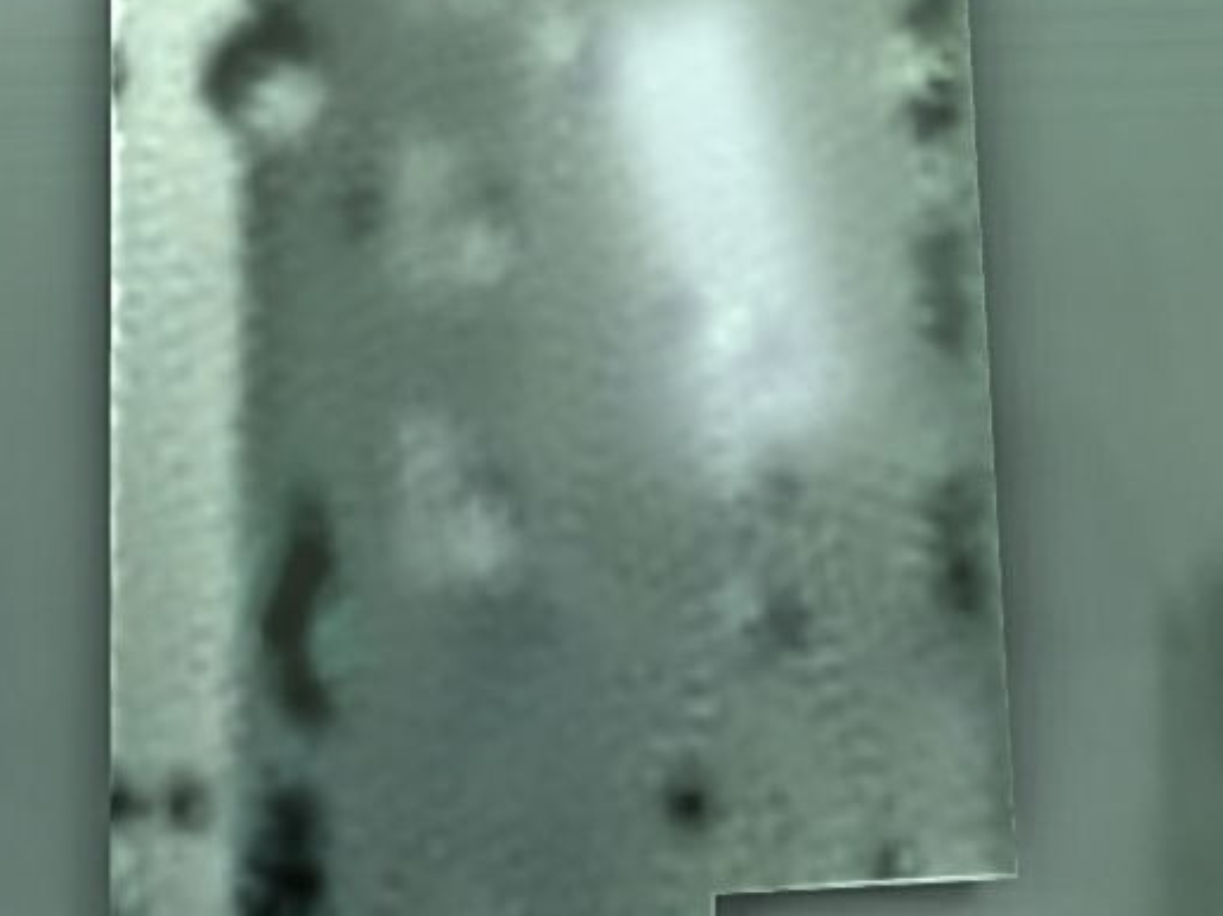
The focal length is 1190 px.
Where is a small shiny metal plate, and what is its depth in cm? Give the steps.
Pixel: (638, 343)
Edge pixels: (111, 247), (981, 247)
Size in pixels = 981 − 111 = 870 px
Actual size ≈ 5.9 cm
Distance = focal length × actual size / size in pixels = 1190 × 5.9 / 870 = 8.1 cm
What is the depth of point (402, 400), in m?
0.079
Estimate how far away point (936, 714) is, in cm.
7.6
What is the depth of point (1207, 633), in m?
0.084
